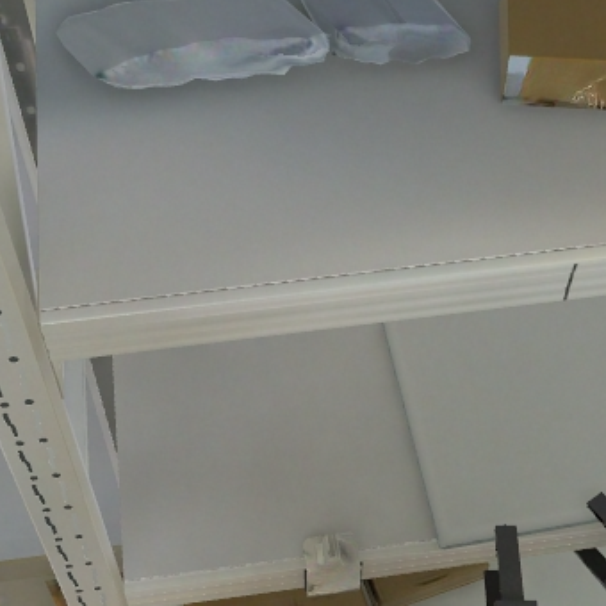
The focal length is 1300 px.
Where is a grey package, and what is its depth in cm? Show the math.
Position in the image: (100, 47)
Edges: (69, 51), (315, 25)
Apparent size = sqrt((315 - 69)**2 + (51 - 25)**2) = 247 px
Actual size ~ 19.1 cm
Distance = focal length * actual size / apparent size = 1300 * 19.1 / 247 = 100.5 cm
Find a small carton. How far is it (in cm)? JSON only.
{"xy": [576, 59], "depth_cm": 95.0}
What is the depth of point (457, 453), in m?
1.336
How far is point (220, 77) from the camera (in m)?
0.995
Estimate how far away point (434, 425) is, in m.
1.356
